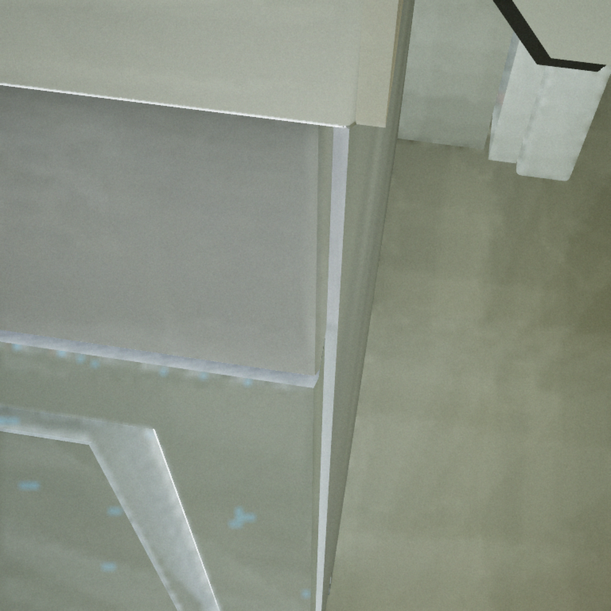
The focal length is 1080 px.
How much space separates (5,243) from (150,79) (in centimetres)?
11.7

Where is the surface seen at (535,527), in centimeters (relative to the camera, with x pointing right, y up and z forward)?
(21.9, -21.2, 102.8)

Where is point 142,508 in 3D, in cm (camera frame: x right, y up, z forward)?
(-7.1, -8.9, 47.1)

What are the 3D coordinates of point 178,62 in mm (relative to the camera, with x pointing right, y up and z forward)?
(-18, 35, 155)

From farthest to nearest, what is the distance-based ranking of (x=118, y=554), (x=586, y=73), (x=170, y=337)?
(x=586, y=73) → (x=118, y=554) → (x=170, y=337)

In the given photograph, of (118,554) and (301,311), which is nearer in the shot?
(301,311)

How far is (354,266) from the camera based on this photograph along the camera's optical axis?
39.0 centimetres

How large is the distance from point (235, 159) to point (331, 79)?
64 mm

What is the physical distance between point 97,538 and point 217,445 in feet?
0.589

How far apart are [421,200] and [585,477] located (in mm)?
348

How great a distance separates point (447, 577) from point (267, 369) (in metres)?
0.744

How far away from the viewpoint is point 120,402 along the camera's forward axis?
347 mm

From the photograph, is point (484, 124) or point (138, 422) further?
point (484, 124)

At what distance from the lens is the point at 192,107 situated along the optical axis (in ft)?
0.547

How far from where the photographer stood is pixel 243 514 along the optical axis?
17.43 inches

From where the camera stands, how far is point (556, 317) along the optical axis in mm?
1129

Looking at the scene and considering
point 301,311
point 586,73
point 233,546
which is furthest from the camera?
point 586,73

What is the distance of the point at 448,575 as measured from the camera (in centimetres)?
100.8

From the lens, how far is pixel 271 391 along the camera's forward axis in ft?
1.046

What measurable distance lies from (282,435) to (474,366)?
77.4 centimetres

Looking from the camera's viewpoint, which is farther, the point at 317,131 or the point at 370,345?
the point at 370,345

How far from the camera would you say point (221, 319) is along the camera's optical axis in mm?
282

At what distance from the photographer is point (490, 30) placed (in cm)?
105.3
